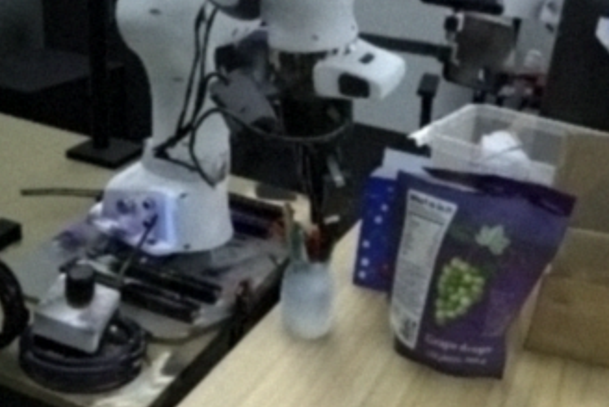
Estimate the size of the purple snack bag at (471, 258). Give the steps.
Physical span: about 23.2 cm
Edge pixels: (447, 375), (489, 174)
Apparent span = sqrt((489 - 447)^2 + (375 - 174)^2) = 205 px
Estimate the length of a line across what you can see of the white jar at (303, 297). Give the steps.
Physical span: about 6.3 cm
Edge pixels: (280, 297), (333, 297)
Apparent span = 333 - 280 = 53 px
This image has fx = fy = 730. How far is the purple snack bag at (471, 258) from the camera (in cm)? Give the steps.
Distance from the camera = focal length * physical span / apparent span = 730 * 23.2 / 205 = 82.6 cm
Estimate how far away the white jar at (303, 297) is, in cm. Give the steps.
Distance from the camera = focal length * physical span / apparent span = 730 * 6.3 / 53 = 86.8 cm
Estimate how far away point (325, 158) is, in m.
0.74
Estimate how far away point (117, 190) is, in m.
1.08
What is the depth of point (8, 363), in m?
0.88
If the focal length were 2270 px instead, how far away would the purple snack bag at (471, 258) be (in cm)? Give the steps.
Distance from the camera = focal length * physical span / apparent span = 2270 * 23.2 / 205 = 256.9 cm
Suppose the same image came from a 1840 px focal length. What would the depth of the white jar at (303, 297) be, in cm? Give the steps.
Distance from the camera = focal length * physical span / apparent span = 1840 * 6.3 / 53 = 218.7 cm
